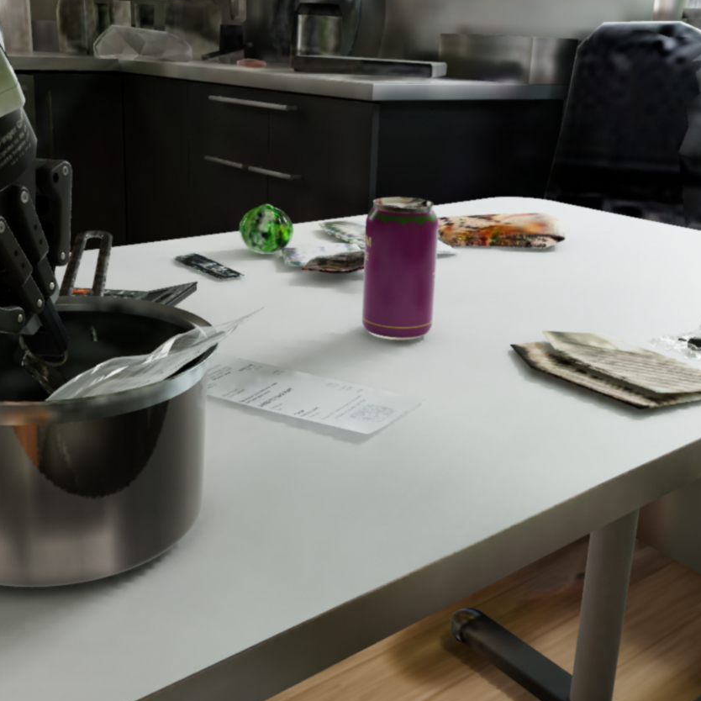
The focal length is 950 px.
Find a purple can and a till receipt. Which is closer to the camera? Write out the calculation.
Purple can: at (389, 276), depth ~ 84.2 cm
Till receipt: at (351, 408), depth ~ 70.4 cm
Compare the depths: 70.4 < 84.2
Closer to the camera: till receipt
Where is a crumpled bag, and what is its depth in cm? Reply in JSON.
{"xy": [529, 229], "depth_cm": 127.2}
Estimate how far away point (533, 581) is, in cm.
182.8
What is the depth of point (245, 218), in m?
1.15
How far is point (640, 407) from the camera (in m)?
0.71
